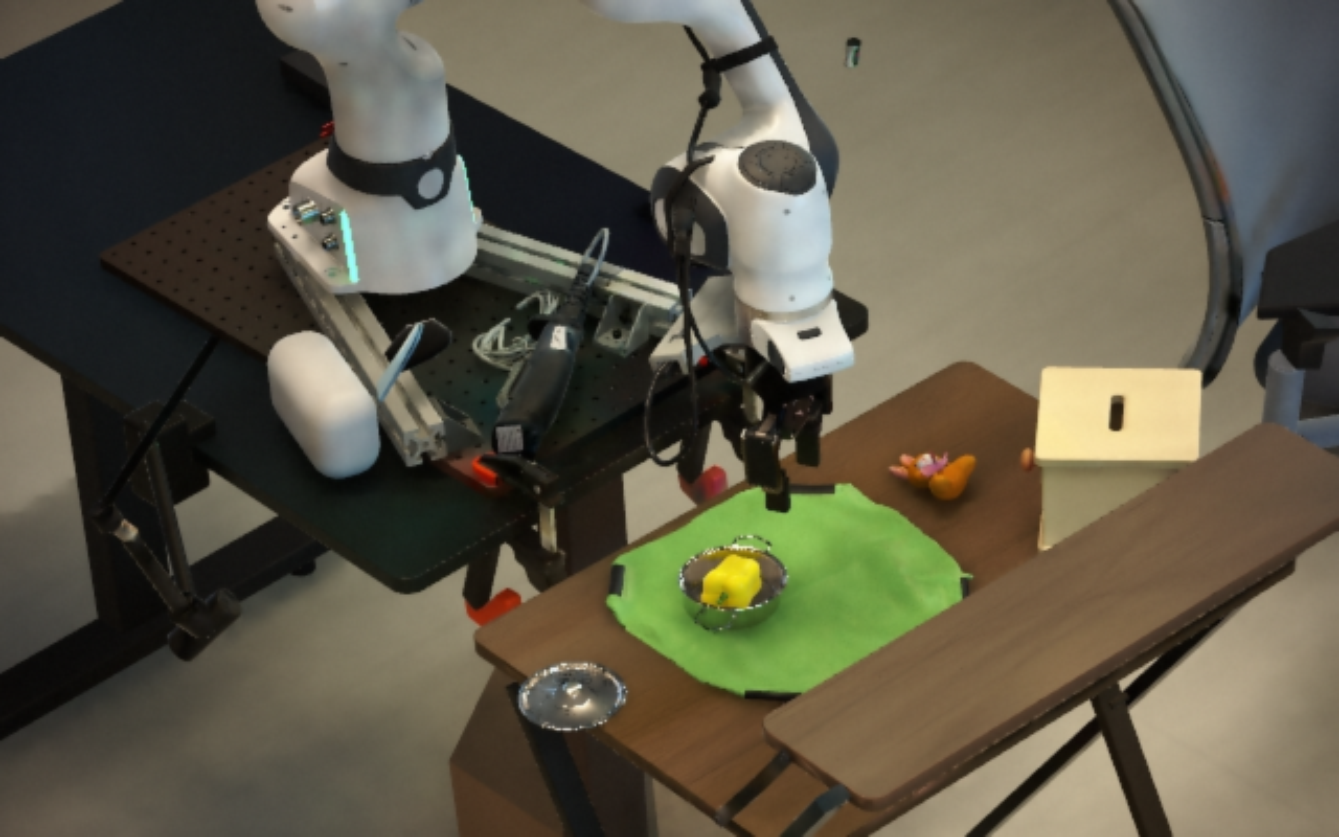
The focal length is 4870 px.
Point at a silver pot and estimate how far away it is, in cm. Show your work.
Location: (768, 578)
Edge pixels: (684, 607), (784, 566)
Apparent size = √((784 - 684)² + (607 - 566)²) = 108 px
Physical size ≈ 10.0 cm
Depth = focal length · physical size / apparent size = 4870 · 10.0 / 108 = 450.9 cm
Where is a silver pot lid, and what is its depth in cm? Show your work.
Location: (601, 697)
Edge pixels: (518, 695), (625, 695)
Apparent size = 625 - 518 = 107 px
Physical size ≈ 9.6 cm
Depth = focal length · physical size / apparent size = 4870 · 9.6 / 107 = 436.9 cm
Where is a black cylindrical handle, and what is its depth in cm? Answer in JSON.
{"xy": [536, 413], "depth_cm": 455.6}
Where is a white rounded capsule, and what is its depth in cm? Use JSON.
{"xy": [306, 369], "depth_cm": 457.3}
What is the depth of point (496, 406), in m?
4.645
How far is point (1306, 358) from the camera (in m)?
4.864
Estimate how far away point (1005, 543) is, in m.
4.517
